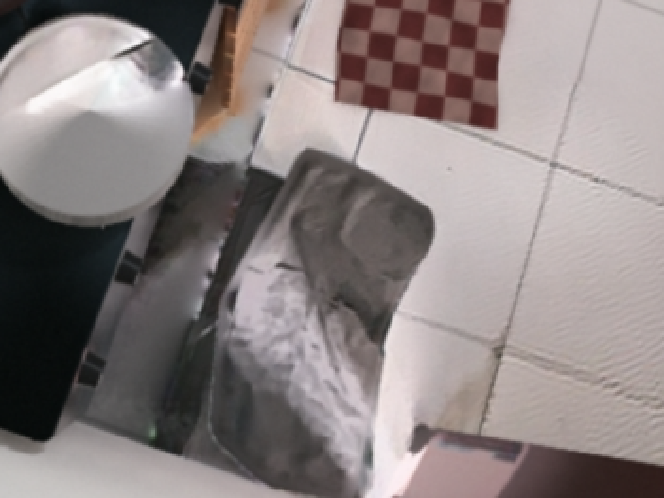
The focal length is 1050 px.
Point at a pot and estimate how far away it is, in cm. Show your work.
Location: (120, 139)
Endpoints: (42, 22), (137, 214)
Span in the image = sqrt((137 - 42)^2 + (214 - 22)^2) = 214 px
Physical span: about 20.5 cm
Depth = focal length * physical span / span in the image = 1050 * 20.5 / 214 = 100.6 cm
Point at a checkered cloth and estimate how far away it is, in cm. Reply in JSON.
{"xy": [422, 31], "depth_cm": 209.3}
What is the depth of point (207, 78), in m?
1.16
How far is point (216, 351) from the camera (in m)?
1.91
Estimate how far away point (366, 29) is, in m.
2.08
